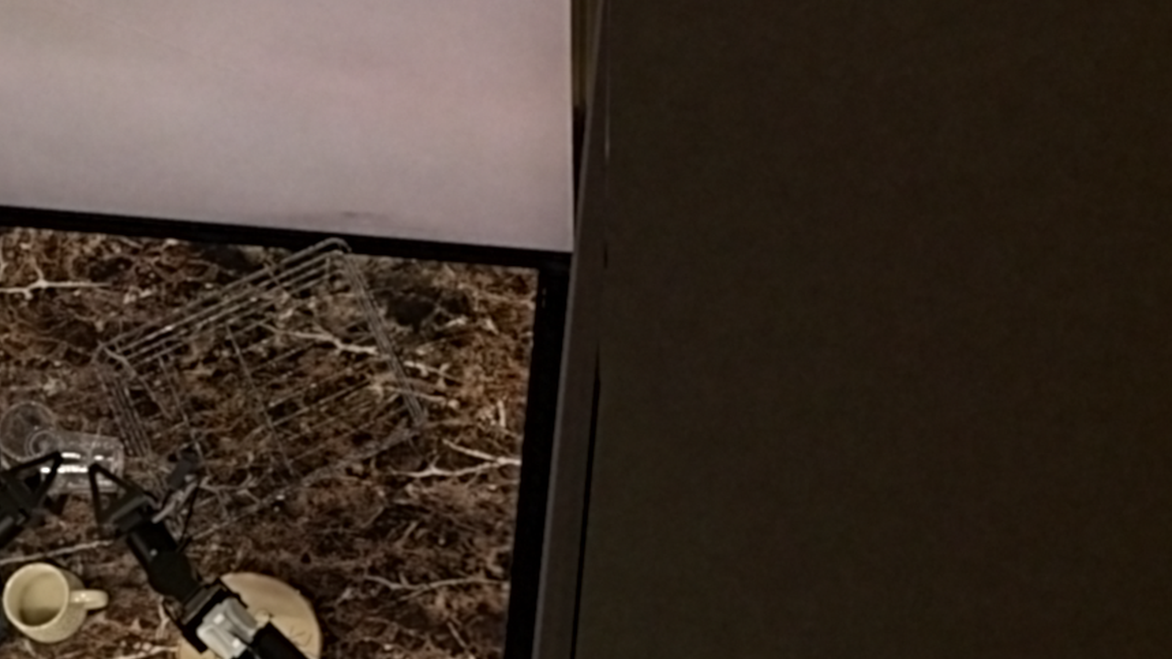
straight-line distance the cream mug at (30,595) to the metal wire dish rack at (403,434) - 0.58 meters.
camera depth of the cream mug at (30,595) - 2.64 meters.
width (the cream mug at (30,595)) - 0.12 meters.
